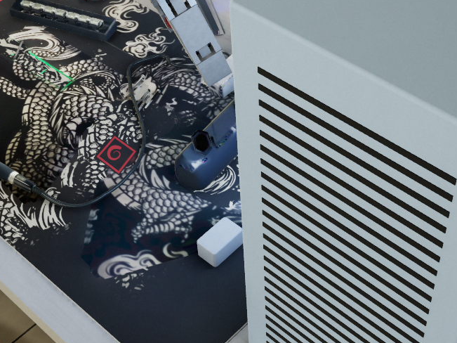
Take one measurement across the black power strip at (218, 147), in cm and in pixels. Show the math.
Real span ≈ 5.4 cm
Endpoints: (199, 130), (231, 160)
Span in pixels = √((231 − 199)² + (160 − 130)²) = 44 px
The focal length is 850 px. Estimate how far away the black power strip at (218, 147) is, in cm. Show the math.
Distance = focal length × real span ÷ span in pixels = 850 × 5.4 ÷ 44 = 104.3 cm
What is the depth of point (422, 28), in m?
0.490
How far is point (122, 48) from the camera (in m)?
1.174
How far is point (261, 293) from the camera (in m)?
0.714
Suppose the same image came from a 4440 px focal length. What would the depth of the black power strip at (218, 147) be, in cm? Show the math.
Distance = focal length × real span ÷ span in pixels = 4440 × 5.4 ÷ 44 = 544.9 cm
